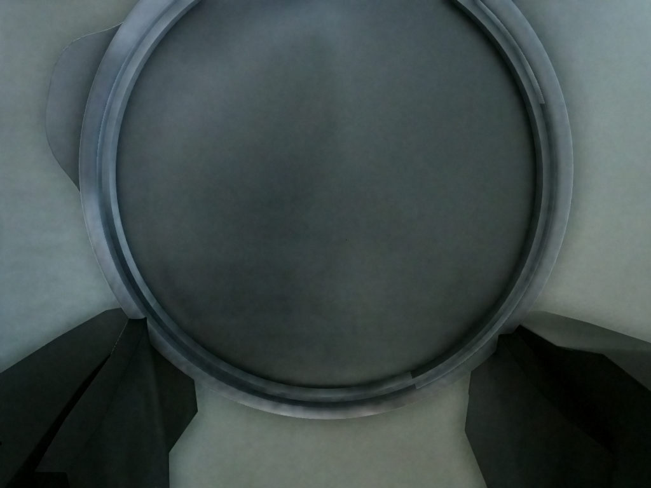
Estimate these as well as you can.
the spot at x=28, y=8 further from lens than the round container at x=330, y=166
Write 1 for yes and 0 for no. 1
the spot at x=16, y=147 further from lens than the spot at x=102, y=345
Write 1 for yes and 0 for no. 1
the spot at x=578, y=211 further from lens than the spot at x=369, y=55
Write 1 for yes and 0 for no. 1
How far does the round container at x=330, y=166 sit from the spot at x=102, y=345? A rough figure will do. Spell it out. four centimetres
